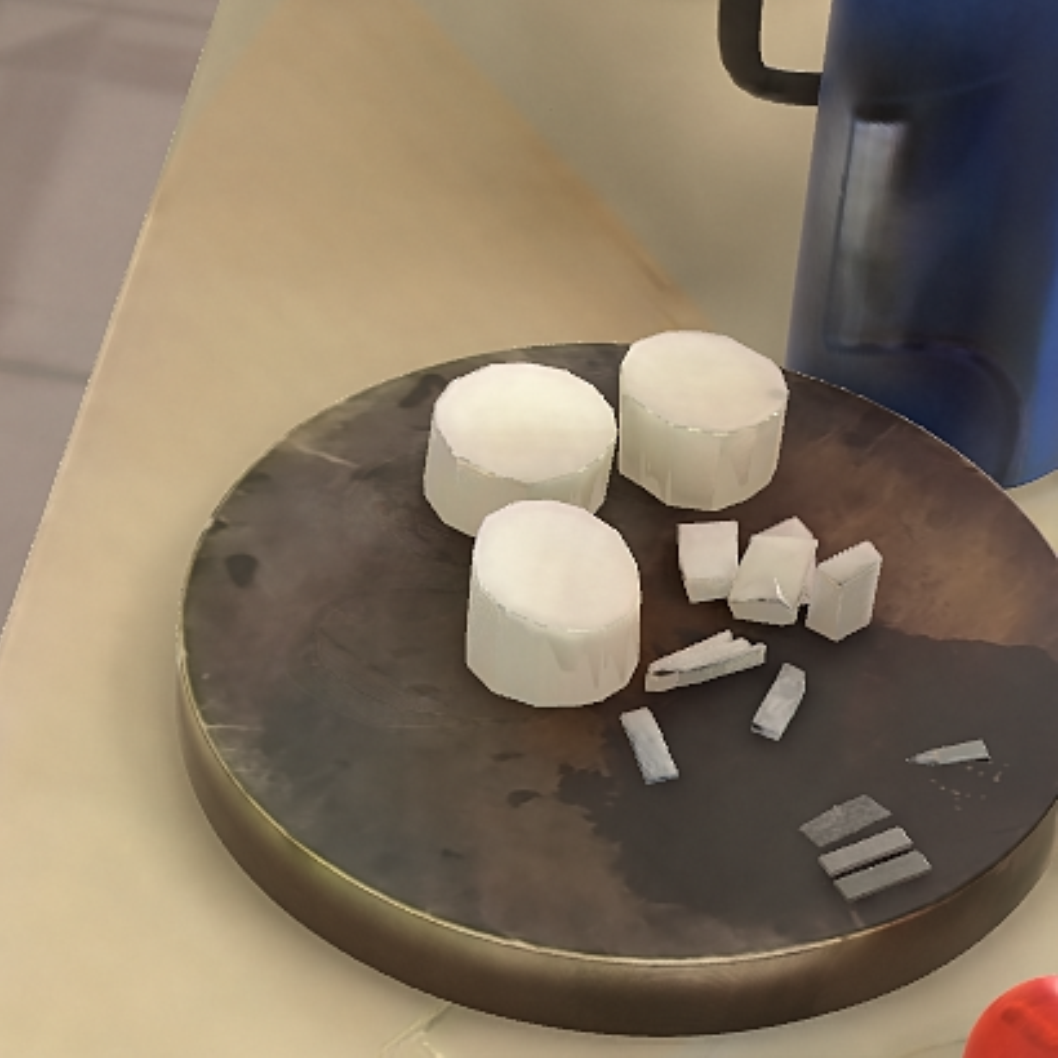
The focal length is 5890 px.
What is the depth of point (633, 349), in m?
2.12
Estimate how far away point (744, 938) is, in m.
1.95
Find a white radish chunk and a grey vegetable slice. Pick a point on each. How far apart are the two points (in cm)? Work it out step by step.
White radish chunk: pixel (778, 566), depth ≈ 206.5 cm
Grey vegetable slice: pixel (886, 876), depth ≈ 197.1 cm
Gap across the image ≈ 10.5 cm
Depth gap = 206.5 - 197.1 = 9.4 cm
Straight-line distance = √(gap across the image² + depth gap²) = √(10.5² + 9.4²) = 14.1 cm
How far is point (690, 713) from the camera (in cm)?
203.1
